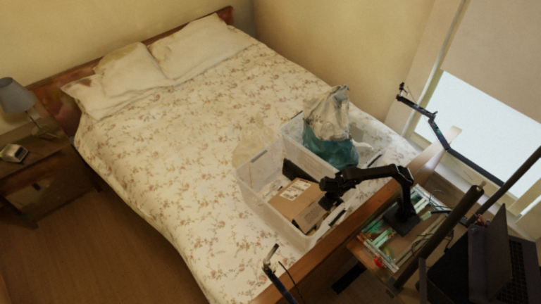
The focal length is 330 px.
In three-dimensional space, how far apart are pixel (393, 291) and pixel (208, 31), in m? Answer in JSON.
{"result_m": 2.31}
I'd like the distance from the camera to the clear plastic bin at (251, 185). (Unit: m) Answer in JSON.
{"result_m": 1.85}
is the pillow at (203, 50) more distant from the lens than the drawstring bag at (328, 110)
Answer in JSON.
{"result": true}
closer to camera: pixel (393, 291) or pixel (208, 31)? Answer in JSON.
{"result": "pixel (393, 291)"}
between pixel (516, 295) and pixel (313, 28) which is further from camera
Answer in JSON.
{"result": "pixel (313, 28)"}
